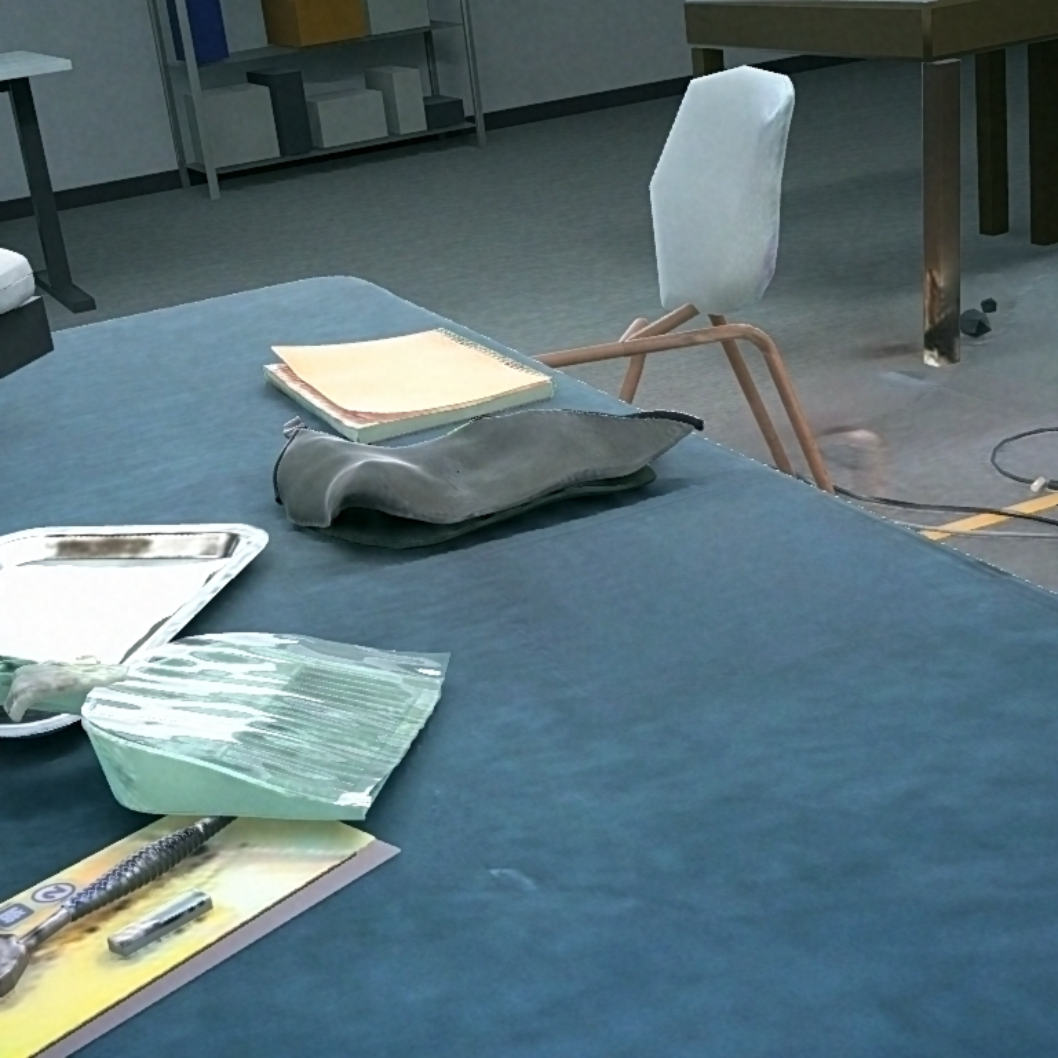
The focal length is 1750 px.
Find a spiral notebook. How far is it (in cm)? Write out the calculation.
Pixel: (430, 375)
Opposite edges: (289, 398), (536, 370)
Size in the image = sqrt((536 - 289)**2 + (398 - 370)**2) = 249 px
Physical size ~ 18.7 cm
Depth = focal length * physical size / size in the image = 1750 * 18.7 / 249 = 131.4 cm
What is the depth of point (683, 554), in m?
0.938
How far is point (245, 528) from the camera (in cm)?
101.5
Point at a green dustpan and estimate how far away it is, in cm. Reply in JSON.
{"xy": [226, 707], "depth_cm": 74.1}
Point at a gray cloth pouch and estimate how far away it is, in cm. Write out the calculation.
Pixel: (335, 475)
Opposite edges: (272, 485), (656, 473)
Size in the image = sqrt((656 - 272)**2 + (485 - 473)**2) = 384 px
Physical size ~ 23.3 cm
Depth = focal length * physical size / size in the image = 1750 * 23.3 / 384 = 106.2 cm
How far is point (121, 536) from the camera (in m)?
1.031
